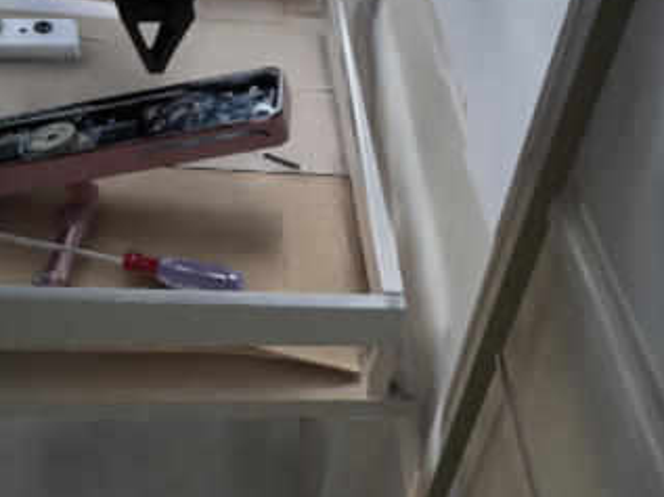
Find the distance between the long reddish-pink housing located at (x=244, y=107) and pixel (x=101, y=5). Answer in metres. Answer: Approximately 0.436 metres.
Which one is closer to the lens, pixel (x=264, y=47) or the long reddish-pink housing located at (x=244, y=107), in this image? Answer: The long reddish-pink housing located at (x=244, y=107) is nearer.
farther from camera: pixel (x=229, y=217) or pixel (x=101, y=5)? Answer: pixel (x=101, y=5)
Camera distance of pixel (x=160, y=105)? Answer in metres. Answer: Somewhere near 0.670 metres.
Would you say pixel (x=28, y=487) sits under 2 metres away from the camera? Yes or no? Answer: Yes.
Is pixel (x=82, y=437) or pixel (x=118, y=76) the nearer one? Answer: Pixel (x=118, y=76) is in front.
